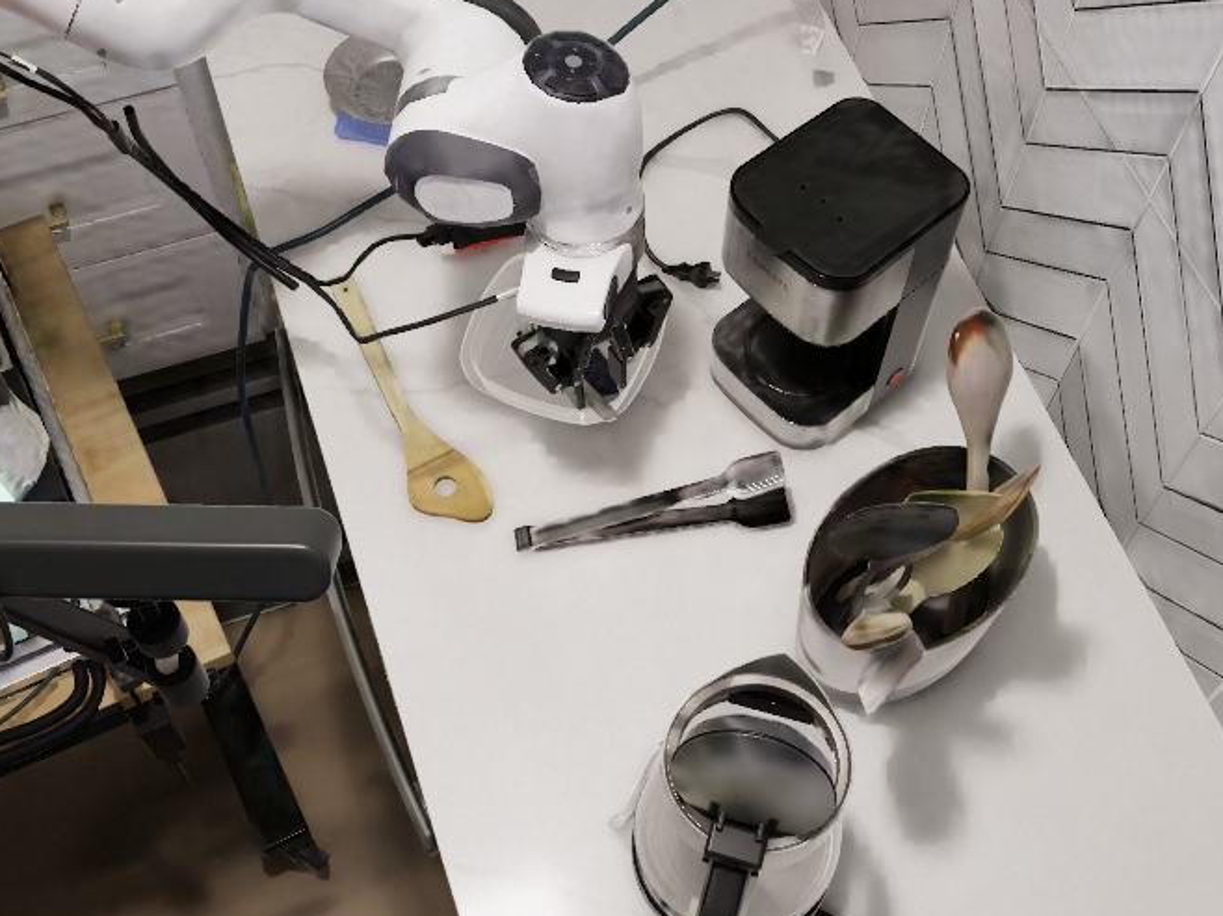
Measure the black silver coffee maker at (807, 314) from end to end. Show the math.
True span: about 30.3 cm
Edge pixels: (767, 436), (879, 102)
Span in the image = sqrt((879 - 767)^2 + (436 - 102)^2) = 352 px
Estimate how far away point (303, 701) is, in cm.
224.1
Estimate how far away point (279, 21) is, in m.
1.62
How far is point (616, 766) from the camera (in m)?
1.24
